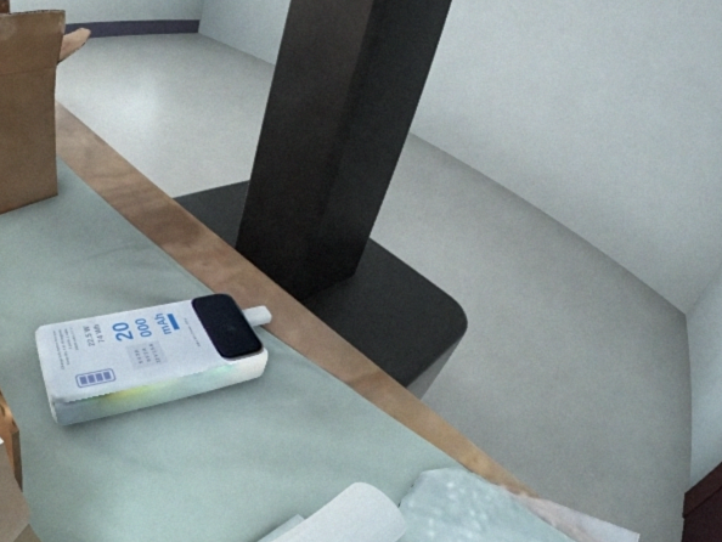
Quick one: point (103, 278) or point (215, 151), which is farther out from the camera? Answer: point (215, 151)
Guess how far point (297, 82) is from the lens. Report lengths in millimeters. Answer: 583 millimeters
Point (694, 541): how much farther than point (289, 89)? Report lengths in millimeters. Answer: 302 millimeters
